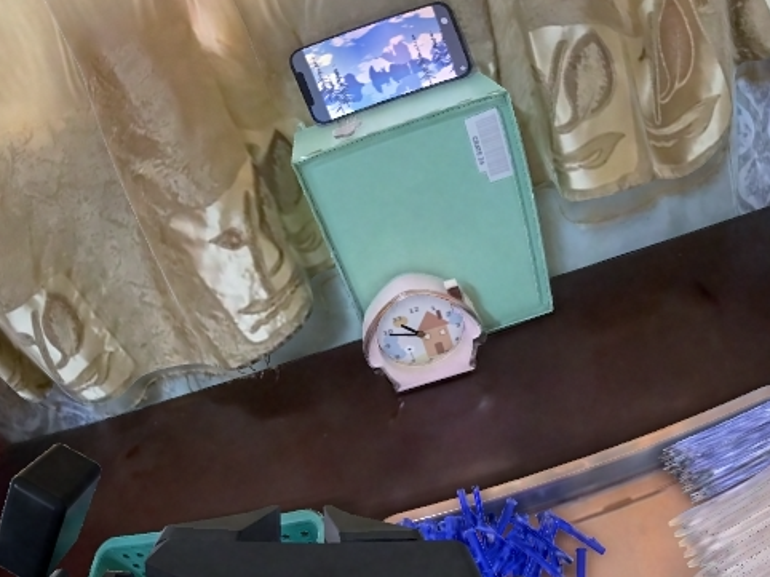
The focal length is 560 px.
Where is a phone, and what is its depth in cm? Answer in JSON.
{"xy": [344, 72], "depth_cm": 48.7}
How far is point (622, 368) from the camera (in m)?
0.468
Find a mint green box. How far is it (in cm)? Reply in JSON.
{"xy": [376, 202], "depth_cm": 49.3}
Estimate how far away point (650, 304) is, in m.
0.511
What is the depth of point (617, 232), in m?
0.626
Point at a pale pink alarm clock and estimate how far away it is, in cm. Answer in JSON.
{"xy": [430, 341], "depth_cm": 52.9}
